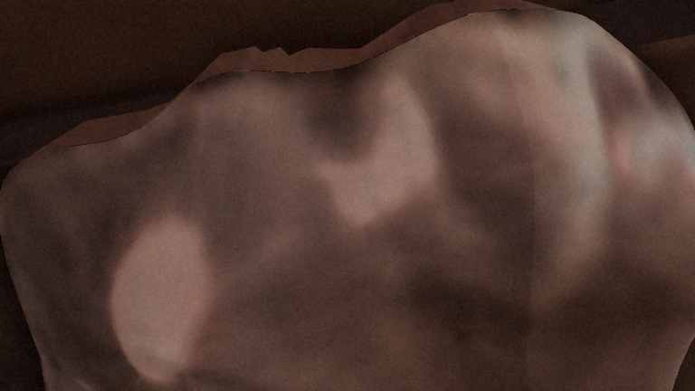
Measured from the camera, point (x=550, y=42) is 3.1 inches away.
Along the camera's viewing axis, point (x=303, y=233) is 3.1 inches out.
In this image, the depth of point (x=689, y=126) is roughly 3.5 inches.
Measured from the camera, point (x=499, y=270) is 3.0 inches away.
The direct distance between point (x=303, y=233) and point (x=639, y=7) works out to 2.5 inches.
For point (x=639, y=7) versus point (x=391, y=226), closer to the camera is point (x=391, y=226).
